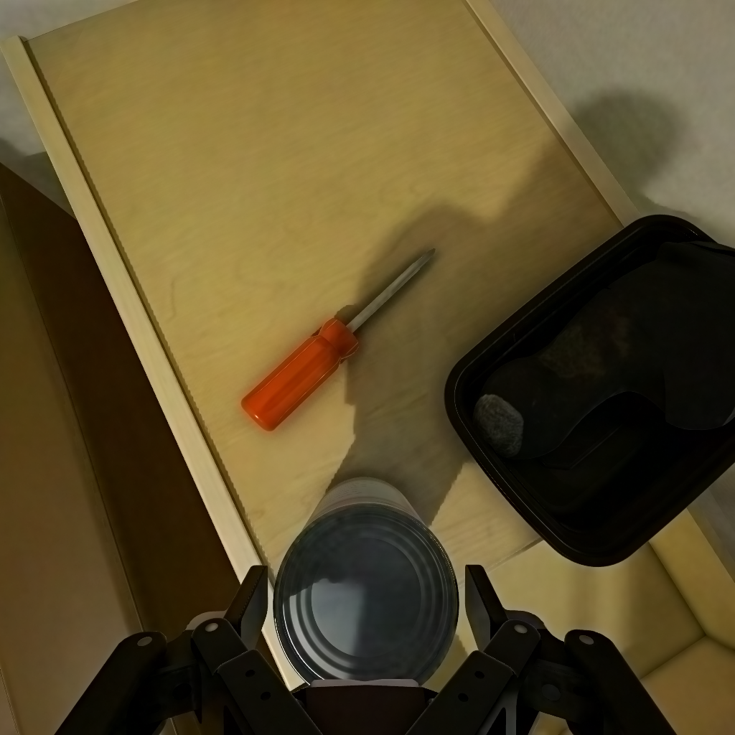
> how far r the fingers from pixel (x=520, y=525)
13.8 centimetres.
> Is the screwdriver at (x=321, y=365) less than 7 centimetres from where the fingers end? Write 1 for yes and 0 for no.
0
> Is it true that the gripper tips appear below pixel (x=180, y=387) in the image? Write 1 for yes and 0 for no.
1.
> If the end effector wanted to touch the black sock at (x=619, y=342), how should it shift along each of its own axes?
Right: 14.8 centimetres, then up: 11.0 centimetres, then forward: 4.7 centimetres.
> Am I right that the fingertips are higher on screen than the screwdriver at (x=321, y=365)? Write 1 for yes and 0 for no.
0.
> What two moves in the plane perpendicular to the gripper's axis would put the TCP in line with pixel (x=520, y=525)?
Right: 10.6 centimetres, then down: 1.6 centimetres.
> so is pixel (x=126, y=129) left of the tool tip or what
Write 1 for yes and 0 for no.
1
